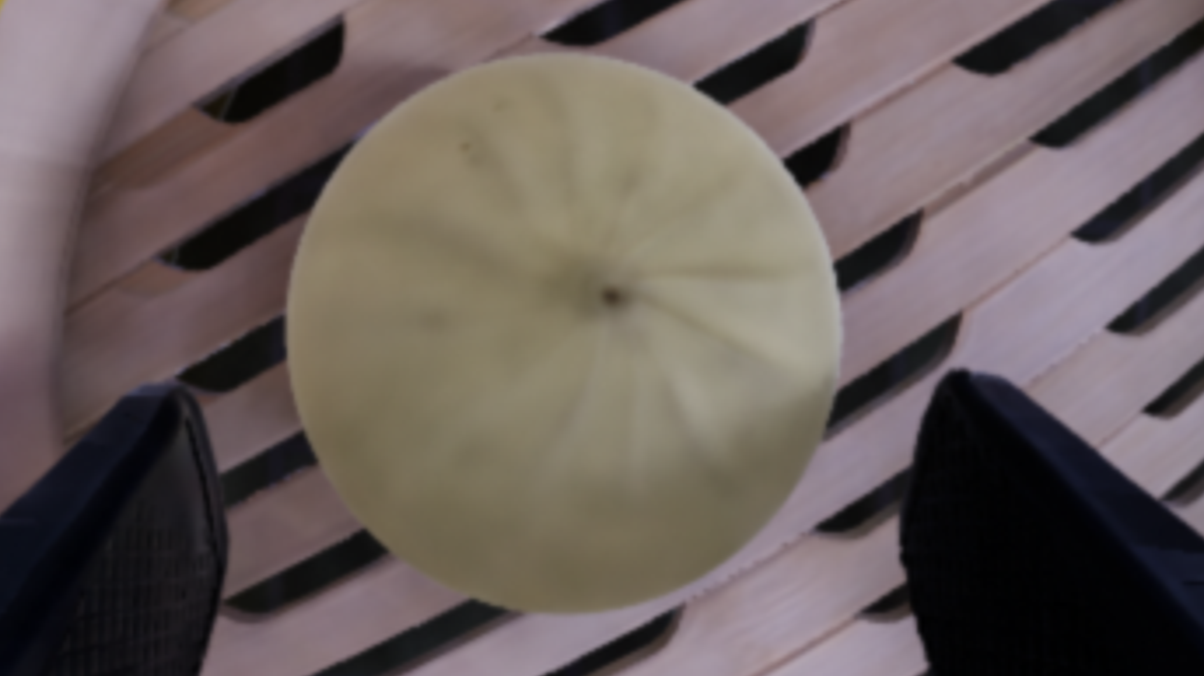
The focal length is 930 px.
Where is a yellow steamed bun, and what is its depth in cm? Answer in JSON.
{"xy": [600, 429], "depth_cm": 7.0}
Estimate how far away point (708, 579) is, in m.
0.108
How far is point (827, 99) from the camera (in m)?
0.107
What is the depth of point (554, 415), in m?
0.070
